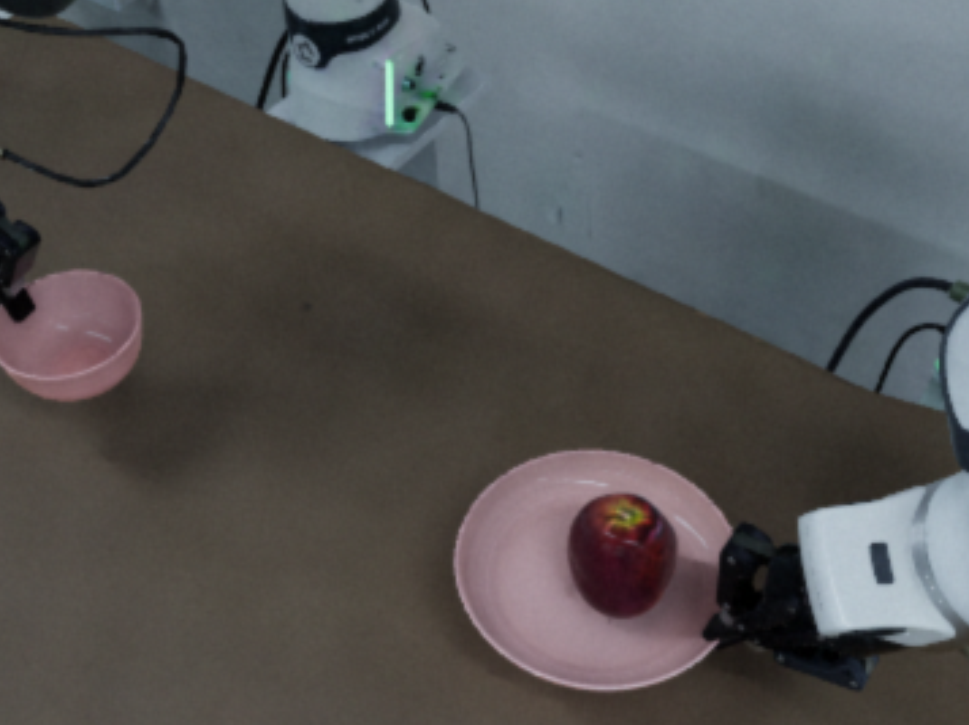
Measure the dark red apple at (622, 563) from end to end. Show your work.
True size: about 8.4 cm
Edges: (622, 492), (622, 618)
Size in the image = 618 - 492 = 126 px
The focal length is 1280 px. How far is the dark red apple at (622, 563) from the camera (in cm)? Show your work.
Depth = focal length * true size / size in the image = 1280 * 8.4 / 126 = 85.3 cm
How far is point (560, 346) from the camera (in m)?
1.110
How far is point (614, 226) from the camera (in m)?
2.059
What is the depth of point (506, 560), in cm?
91.0
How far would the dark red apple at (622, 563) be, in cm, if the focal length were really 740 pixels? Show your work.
Depth = focal length * true size / size in the image = 740 * 8.4 / 126 = 49.3 cm
